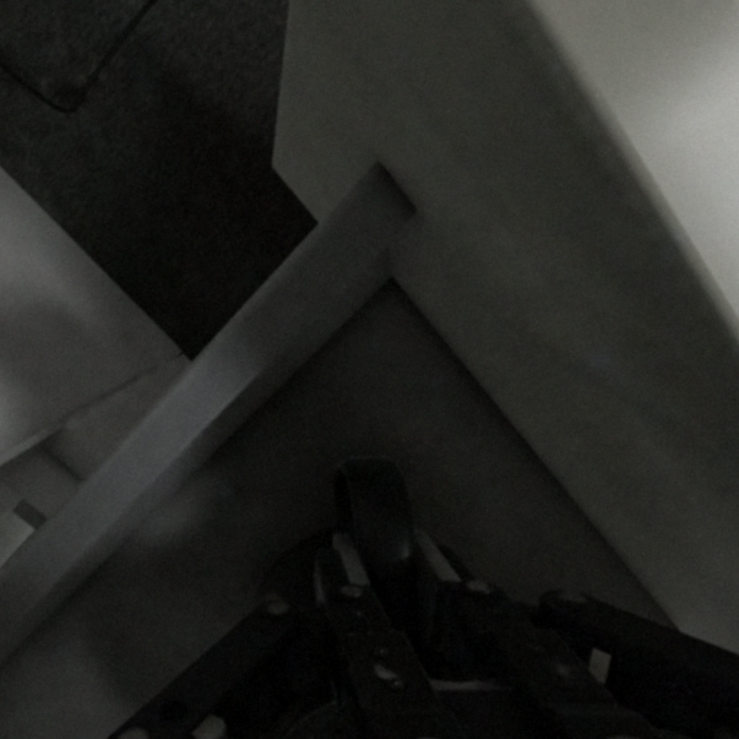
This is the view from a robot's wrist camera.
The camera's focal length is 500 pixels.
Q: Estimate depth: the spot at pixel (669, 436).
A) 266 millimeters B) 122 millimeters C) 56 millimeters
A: B)
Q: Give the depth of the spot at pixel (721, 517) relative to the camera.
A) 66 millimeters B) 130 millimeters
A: B)
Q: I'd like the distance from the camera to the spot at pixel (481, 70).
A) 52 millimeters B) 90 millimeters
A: B)
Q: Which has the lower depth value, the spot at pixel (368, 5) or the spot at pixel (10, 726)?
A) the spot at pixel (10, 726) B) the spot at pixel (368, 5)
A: B)
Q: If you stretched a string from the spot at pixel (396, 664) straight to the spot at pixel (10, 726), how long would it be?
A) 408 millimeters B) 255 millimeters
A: B)
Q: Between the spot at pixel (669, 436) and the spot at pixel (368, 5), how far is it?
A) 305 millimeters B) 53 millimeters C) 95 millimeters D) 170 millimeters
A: C)
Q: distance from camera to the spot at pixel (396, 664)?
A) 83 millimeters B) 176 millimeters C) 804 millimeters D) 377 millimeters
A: A)
